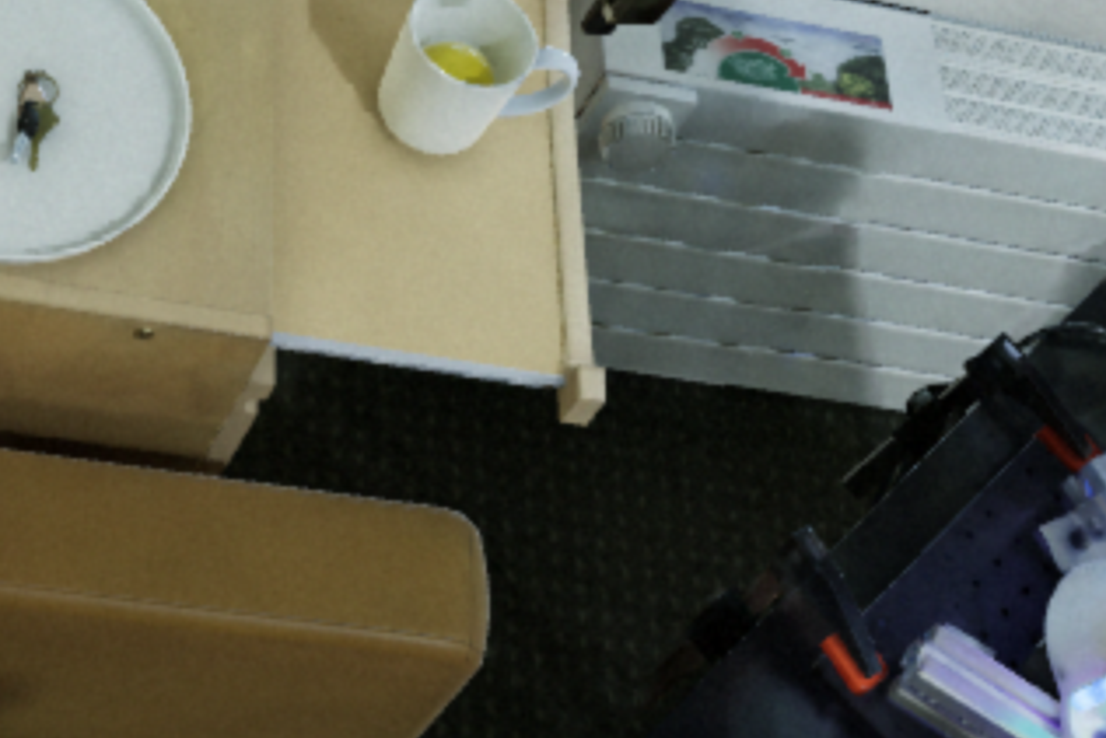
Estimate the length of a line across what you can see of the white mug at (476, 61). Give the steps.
Real span ~ 12.2 cm
Endpoints: (402, 141), (524, 12)
Apparent span = sqrt((524 - 402)**2 + (141 - 12)**2) = 178 px
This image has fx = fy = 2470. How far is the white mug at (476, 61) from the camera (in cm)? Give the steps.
Distance = focal length * real span / apparent span = 2470 * 12.2 / 178 = 169.3 cm
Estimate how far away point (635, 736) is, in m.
2.333
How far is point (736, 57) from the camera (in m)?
1.987
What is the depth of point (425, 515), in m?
1.585
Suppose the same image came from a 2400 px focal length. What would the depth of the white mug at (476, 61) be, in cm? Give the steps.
Distance = focal length * real span / apparent span = 2400 * 12.2 / 178 = 164.5 cm
